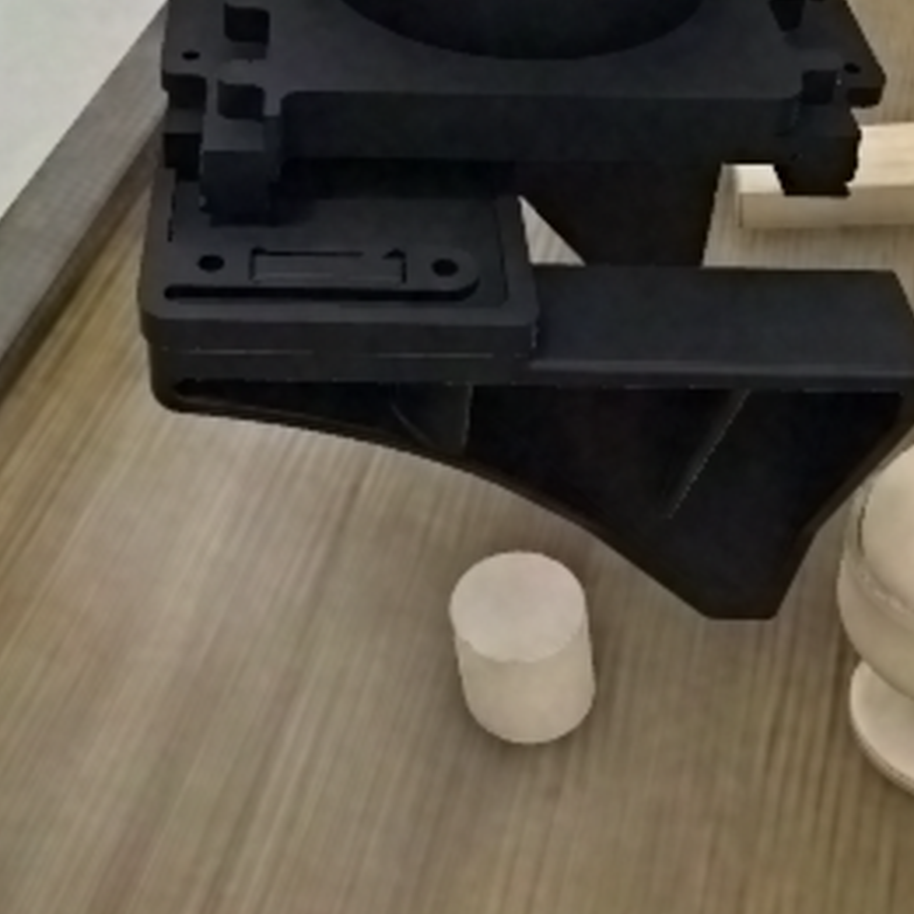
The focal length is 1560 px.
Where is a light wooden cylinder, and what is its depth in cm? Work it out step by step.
Pixel: (523, 688)
Edge pixels: (508, 553), (539, 741)
Size in pixels = sqrt((539 - 508)^2 + (741 - 553)^2) = 191 px
True size: about 4.0 cm
Distance = focal length * true size / size in pixels = 1560 * 4.0 / 191 = 32.7 cm
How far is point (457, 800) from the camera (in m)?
0.33
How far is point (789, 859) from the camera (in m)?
0.31
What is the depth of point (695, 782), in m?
0.33
